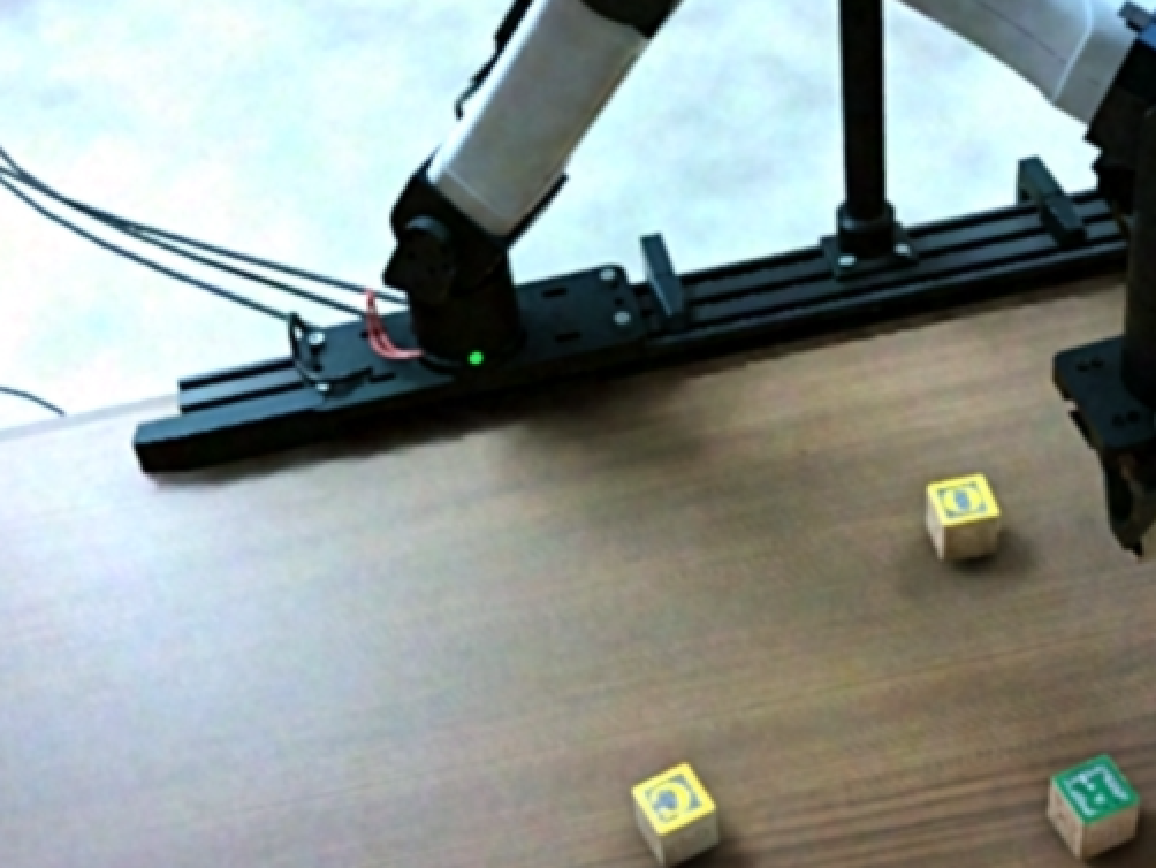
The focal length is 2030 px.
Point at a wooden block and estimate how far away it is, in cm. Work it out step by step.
Pixel: (954, 514)
Opposite edges: (955, 480), (971, 557)
Span in the image = sqrt((971 - 955)^2 + (557 - 480)^2) = 79 px
Physical span: about 4.1 cm
Depth = focal length * physical span / span in the image = 2030 * 4.1 / 79 = 105.4 cm
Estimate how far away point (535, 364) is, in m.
1.17
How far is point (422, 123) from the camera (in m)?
2.62
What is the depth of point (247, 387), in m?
1.19
